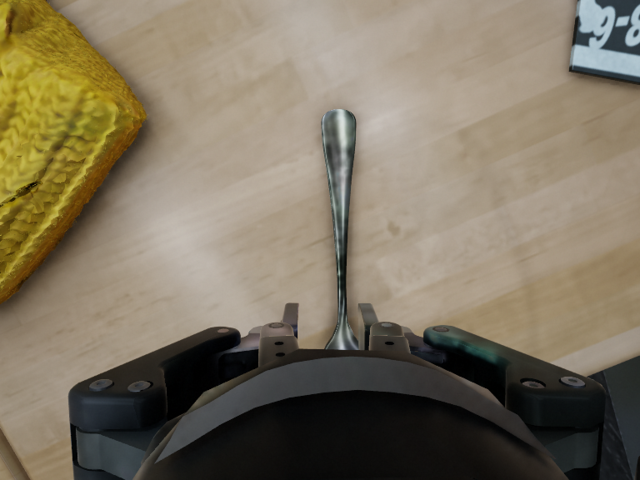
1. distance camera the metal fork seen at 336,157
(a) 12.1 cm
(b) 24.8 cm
(b) 24.8 cm
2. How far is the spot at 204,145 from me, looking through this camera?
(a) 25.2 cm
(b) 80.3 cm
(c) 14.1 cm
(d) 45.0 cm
(a) 25.2 cm
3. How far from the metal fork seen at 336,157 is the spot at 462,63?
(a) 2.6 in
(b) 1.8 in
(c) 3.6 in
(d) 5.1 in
(c) 3.6 in
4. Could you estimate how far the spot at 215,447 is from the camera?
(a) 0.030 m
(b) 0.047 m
(b) 0.047 m
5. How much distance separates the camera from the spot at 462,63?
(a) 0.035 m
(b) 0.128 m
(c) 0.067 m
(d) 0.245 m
(d) 0.245 m
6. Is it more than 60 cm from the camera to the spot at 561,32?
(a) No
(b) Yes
(a) No
